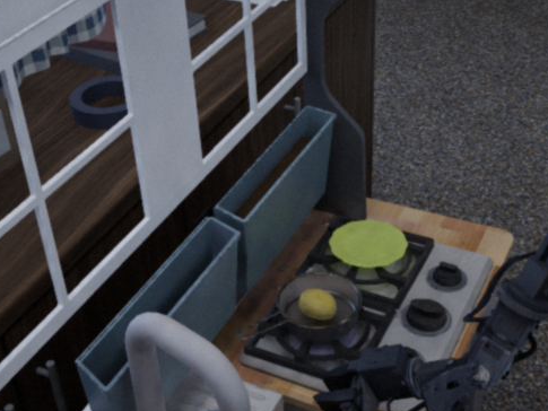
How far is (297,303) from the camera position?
106.1 centimetres

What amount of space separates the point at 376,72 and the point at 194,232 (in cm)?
185.6

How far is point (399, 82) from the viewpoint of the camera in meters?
2.664

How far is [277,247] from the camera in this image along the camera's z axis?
110.3 centimetres

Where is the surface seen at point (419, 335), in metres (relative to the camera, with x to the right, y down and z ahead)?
(0.168, 0.150, 1.036)

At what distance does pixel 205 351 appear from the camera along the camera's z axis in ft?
2.307

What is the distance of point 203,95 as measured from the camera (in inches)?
49.15

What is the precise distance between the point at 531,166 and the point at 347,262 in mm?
1307

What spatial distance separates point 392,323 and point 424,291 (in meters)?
0.070

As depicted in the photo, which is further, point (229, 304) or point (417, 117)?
point (417, 117)

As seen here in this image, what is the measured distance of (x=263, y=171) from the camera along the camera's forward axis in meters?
1.081

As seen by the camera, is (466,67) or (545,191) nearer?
(545,191)

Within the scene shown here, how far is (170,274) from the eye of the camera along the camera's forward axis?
925 millimetres

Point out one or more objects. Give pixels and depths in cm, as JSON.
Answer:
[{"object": "stove knob", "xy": [433, 320], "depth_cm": 103.8}, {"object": "light green plate", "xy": [358, 243], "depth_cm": 114.0}, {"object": "yellow potato", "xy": [325, 306], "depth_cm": 101.1}, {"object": "metal pot", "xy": [289, 317], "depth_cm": 104.2}, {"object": "tap spout", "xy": [200, 360], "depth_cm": 70.1}]

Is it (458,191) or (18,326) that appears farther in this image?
(458,191)

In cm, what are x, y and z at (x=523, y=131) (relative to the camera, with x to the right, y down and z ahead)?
(66.8, -19.8, 241.0)

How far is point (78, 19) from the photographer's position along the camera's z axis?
0.700 m

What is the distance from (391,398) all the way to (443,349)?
0.675 ft
